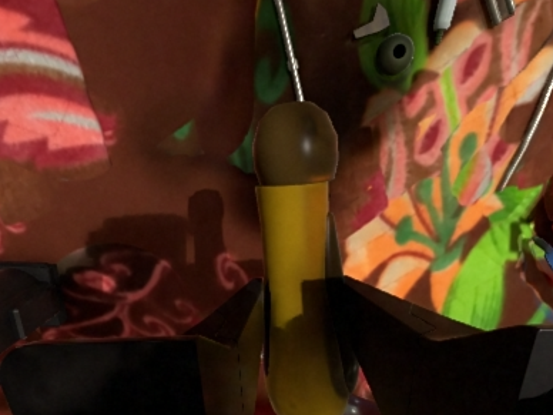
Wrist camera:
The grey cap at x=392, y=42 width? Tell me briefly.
Around 1.0 in, I'd say.

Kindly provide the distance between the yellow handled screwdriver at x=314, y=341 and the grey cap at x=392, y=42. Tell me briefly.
About 8.1 in, straight-line.

